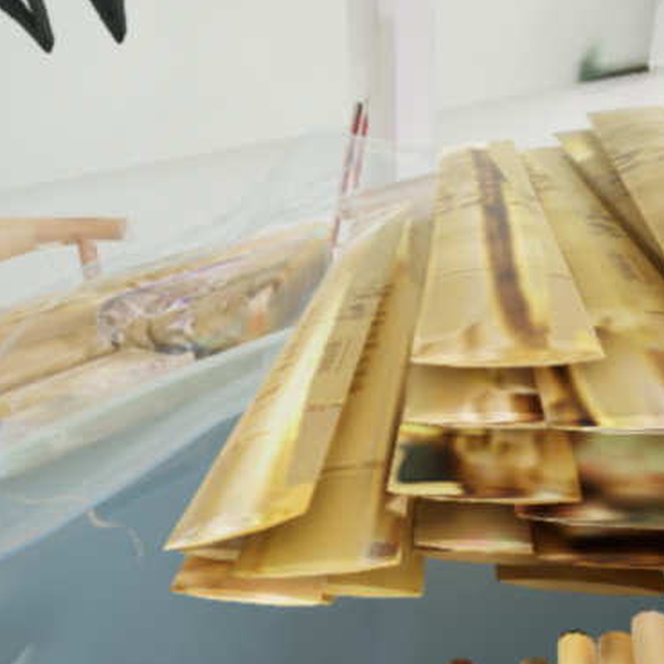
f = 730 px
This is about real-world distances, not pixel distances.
Going straight from point 283,492 to point 598,353 covers 6.2 centimeters.
The real-world distance between point 270,382 and point 364,254 is approximately 11.6 centimeters.
From where the picture was taken, point 364,254 is about 31.3 centimeters away.
In the depth comparison of point 270,382 and point 587,556, the closer one is point 587,556.
In this image, the depth of point 598,353 is roughly 13.7 centimeters.
Of point 569,580 and point 661,157, the one in front from the camera's view is point 569,580.
A string stretched from point 587,556 to point 569,580 would measure 2.5 centimeters.
